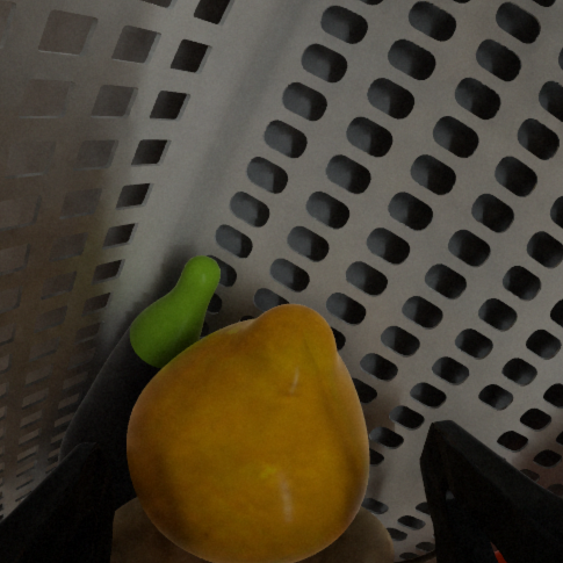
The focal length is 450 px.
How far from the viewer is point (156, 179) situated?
3.54 inches

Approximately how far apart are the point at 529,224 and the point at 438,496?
63 mm

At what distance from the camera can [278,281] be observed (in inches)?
4.38

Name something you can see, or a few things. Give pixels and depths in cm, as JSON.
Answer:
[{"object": "yellow lemon", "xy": [226, 435], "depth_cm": 7.3}]

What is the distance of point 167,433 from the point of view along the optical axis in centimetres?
7.6

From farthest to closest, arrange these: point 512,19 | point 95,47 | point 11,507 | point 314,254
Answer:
point 11,507
point 314,254
point 512,19
point 95,47

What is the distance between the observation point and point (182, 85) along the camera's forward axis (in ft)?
0.252

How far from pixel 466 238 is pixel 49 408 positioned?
119mm

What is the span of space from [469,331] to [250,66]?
0.083 metres

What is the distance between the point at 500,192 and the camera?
0.088 metres

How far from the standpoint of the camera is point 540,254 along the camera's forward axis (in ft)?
0.321

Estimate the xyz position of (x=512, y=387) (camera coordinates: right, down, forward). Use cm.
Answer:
(6.0, 2.8, 10.6)

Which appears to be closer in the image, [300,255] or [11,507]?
[300,255]

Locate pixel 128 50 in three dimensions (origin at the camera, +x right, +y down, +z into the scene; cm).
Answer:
(-3.8, -5.8, 9.9)

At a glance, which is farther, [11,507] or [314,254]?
[11,507]

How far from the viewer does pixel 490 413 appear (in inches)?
4.35

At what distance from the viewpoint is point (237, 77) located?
0.088 meters

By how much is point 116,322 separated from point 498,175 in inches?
4.00
